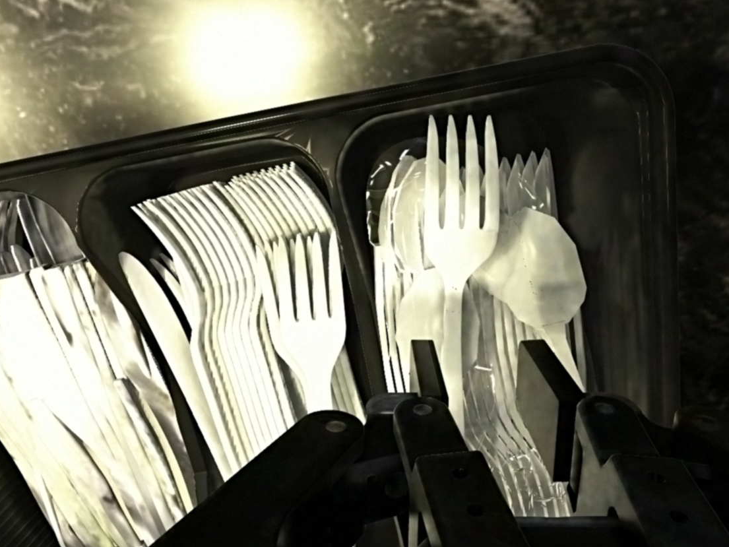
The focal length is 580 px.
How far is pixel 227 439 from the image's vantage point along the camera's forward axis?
0.832ft

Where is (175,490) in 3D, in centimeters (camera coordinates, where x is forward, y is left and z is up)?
(28.5, 9.3, -10.7)

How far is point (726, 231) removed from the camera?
273mm

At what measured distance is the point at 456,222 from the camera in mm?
202

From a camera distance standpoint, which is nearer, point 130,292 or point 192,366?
point 130,292

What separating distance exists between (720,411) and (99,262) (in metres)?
0.199

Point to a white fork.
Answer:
(457, 254)

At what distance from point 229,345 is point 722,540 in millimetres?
207

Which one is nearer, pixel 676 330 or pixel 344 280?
pixel 676 330

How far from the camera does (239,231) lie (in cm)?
23.7

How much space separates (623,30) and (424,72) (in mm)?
87

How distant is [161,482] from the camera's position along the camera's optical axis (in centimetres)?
28.1

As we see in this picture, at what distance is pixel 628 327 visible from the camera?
0.228m

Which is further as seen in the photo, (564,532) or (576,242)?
(576,242)

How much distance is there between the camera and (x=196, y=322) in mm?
233

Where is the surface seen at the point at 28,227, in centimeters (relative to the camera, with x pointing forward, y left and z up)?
(24.0, 13.8, 1.9)

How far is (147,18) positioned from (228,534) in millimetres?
230

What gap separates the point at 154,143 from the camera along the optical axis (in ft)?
0.617
